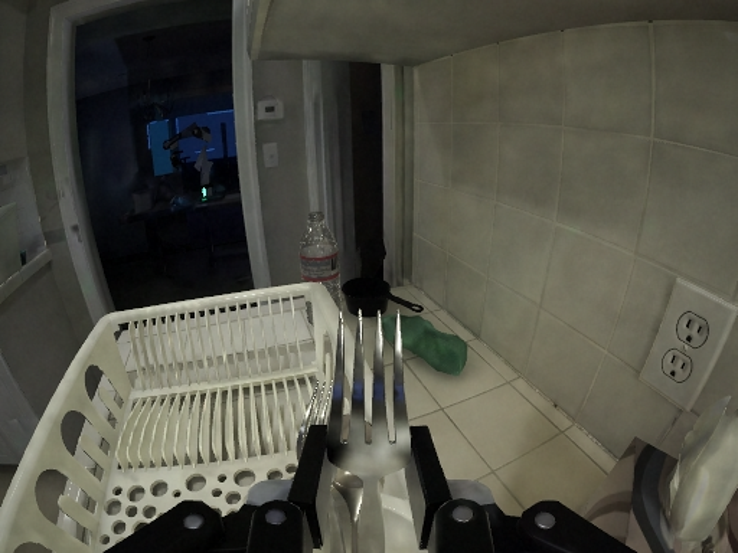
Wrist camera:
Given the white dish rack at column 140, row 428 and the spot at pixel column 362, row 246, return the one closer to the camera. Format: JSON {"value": "white dish rack at column 140, row 428"}
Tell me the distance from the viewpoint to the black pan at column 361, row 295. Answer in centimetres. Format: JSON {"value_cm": 67.5}
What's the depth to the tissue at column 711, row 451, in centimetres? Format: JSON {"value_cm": 10.5}
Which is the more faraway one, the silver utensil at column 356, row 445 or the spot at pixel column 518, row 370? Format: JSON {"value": "spot at pixel column 518, row 370"}
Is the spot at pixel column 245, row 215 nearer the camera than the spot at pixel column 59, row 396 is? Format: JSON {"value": false}
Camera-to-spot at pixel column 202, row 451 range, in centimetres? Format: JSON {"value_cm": 29.5}
